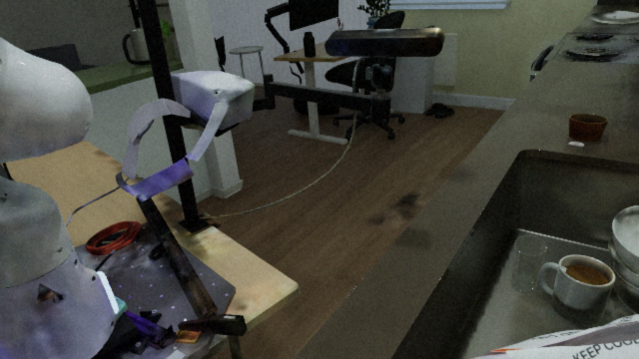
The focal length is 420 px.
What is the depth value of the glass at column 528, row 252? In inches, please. 34.8in
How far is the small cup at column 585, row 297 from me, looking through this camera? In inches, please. 29.6in
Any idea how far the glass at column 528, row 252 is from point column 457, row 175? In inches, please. 8.7in
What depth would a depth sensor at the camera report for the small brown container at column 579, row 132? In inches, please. 38.3in
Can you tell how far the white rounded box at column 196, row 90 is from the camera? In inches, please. 33.3in
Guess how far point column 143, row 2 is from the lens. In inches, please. 29.3in
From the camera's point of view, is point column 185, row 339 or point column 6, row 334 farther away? point column 185, row 339
